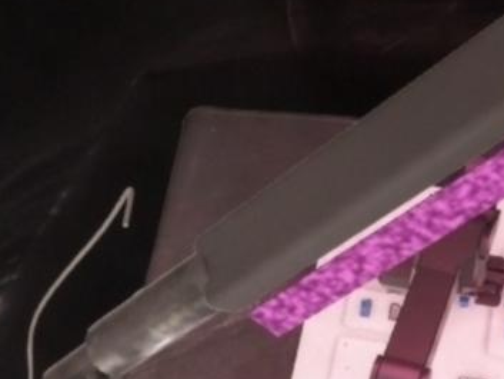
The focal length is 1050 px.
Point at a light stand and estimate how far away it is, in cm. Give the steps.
Location: (413, 152)
Opposite edges: (344, 131), (396, 208)
Span in the image = √((396 - 344)² + (208 - 131)²) = 93 px
True span ≈ 5.6 cm
Depth = focal length × true span / span in the image = 1050 × 5.6 / 93 = 63.2 cm
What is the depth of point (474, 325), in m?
1.300
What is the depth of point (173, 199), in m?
1.453
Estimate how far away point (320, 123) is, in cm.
147.9
